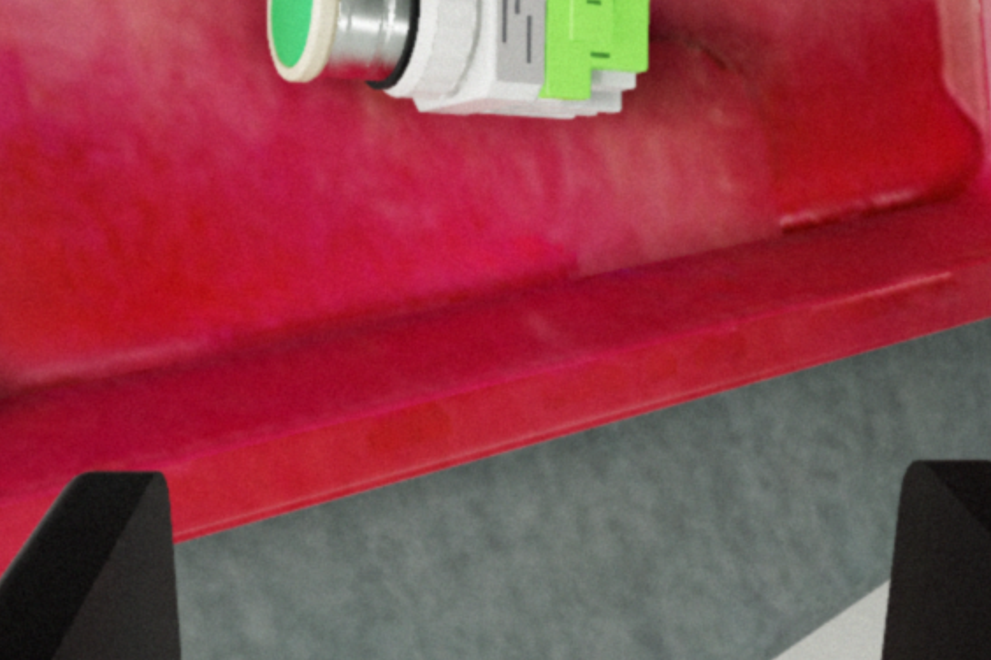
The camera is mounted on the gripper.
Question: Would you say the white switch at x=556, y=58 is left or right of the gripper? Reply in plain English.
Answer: To line up with the white switch at x=556, y=58, the gripper must shift right.

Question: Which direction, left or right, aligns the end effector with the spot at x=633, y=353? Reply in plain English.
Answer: Compared with the jaws, the spot at x=633, y=353 is off to the right.

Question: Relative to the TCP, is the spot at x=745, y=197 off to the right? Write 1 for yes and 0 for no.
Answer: 1

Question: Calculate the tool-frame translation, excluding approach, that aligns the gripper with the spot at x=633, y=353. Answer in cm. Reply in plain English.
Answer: Aligning the claw with the spot at x=633, y=353 in the gripper frame takes 2.8 centimetres right and 2.9 centimetres down.

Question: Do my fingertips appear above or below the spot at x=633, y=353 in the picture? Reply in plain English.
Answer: The fingertips appear below the spot at x=633, y=353 in the picture.

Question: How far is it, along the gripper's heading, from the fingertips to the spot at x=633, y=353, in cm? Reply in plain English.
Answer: Along the tool axis, the spot at x=633, y=353 sits beyond the tool tip by 14.1 centimetres.

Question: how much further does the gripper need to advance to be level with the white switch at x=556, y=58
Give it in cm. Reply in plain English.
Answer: Only counting the approach direction, the white switch at x=556, y=58 is forward of the fingertip plane by 13.8 centimetres.

